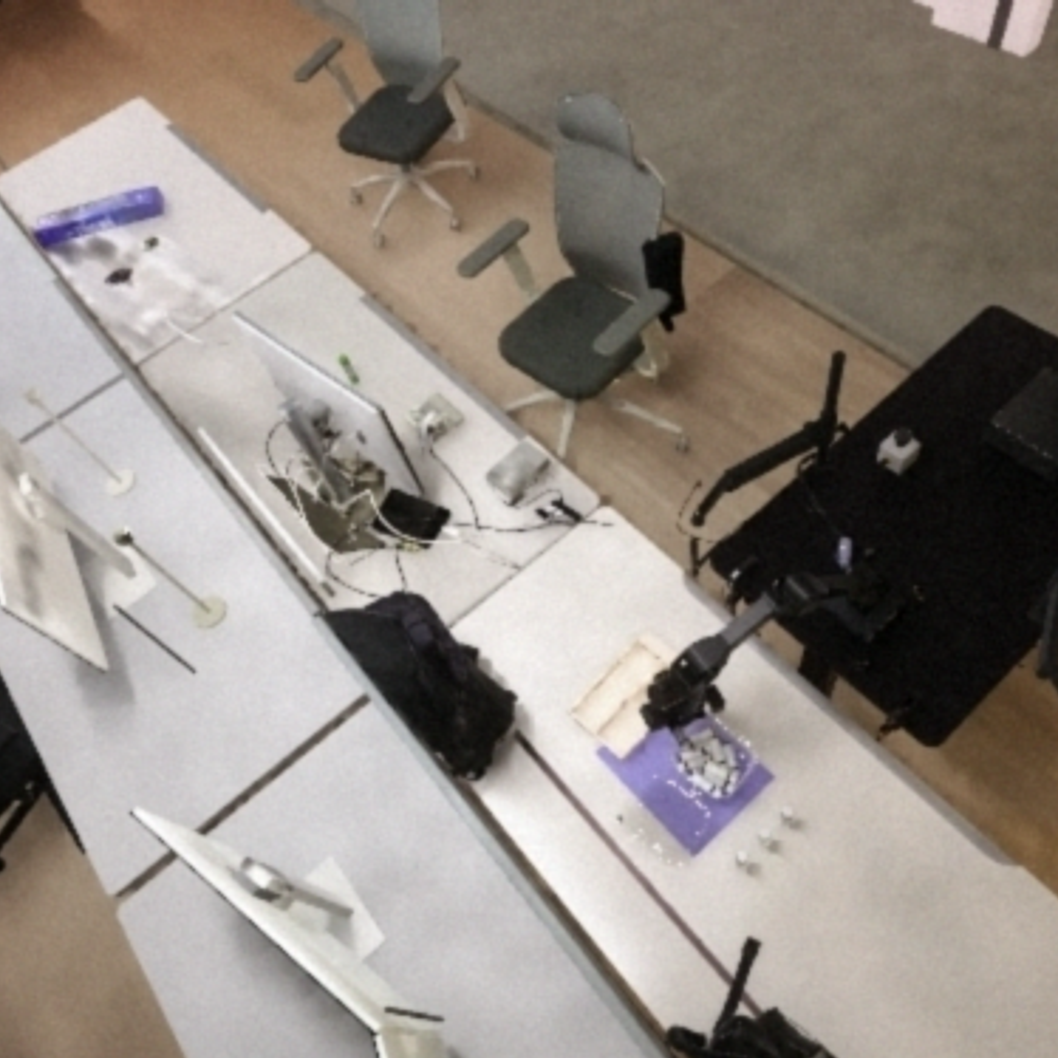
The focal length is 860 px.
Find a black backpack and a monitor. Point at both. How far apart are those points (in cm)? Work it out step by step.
Black backpack: at (428, 674), depth ≈ 175.1 cm
Monitor: at (306, 386), depth ≈ 235.0 cm
Difference across the image ≈ 81.1 cm
Depth difference = 235.0 − 175.1 = 59.9 cm
Total distance = √(difference across the image² + depth difference²) = √(81.1² + 59.9²) = 100.8 cm
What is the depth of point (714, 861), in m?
1.875
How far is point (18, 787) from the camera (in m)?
2.538
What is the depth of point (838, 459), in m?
2.321
